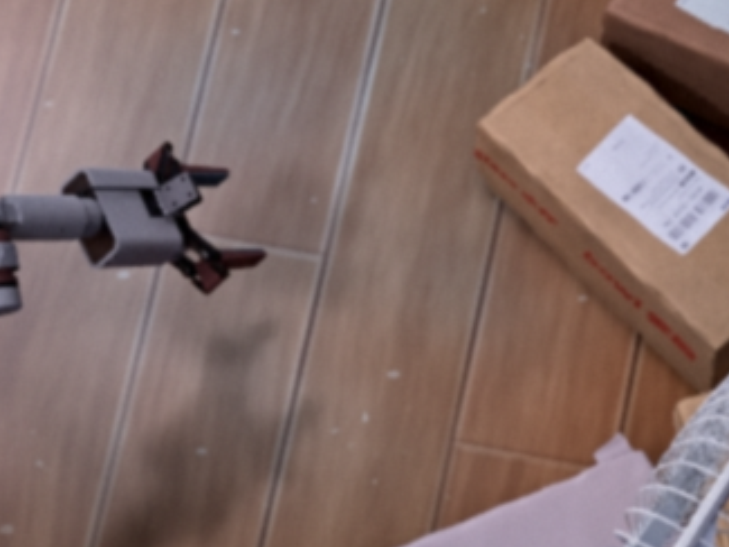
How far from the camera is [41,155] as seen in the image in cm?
439.4

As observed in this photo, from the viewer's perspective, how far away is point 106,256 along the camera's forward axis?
4043 millimetres

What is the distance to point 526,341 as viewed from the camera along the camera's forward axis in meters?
4.313

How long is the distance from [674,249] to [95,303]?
21.55 inches

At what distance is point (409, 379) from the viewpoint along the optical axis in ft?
14.106

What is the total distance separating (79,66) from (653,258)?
1.988ft

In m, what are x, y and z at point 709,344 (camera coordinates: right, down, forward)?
(0.311, 0.064, 4.179)

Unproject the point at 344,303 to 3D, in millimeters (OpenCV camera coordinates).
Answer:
(-19, 28, 4331)

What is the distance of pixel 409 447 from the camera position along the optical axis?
168.25 inches

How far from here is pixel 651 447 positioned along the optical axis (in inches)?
168.11

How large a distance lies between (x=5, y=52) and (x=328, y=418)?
0.487 metres

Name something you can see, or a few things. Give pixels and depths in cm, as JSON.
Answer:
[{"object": "long brown box", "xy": [608, 131], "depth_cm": 425.8}]

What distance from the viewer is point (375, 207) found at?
4369 mm

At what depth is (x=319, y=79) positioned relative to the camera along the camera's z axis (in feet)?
14.507

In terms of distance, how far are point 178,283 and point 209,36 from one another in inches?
10.12
